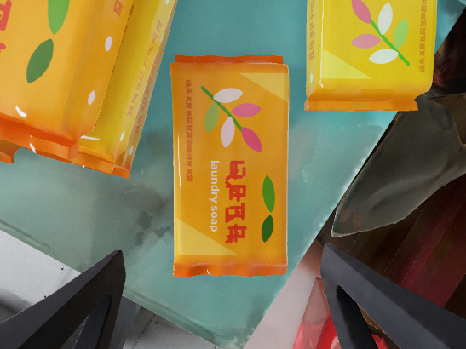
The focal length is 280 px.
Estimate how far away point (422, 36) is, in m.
0.15
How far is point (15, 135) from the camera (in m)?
0.10
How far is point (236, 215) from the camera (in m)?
0.15
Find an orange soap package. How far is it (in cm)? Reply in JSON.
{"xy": [244, 125], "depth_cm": 14.9}
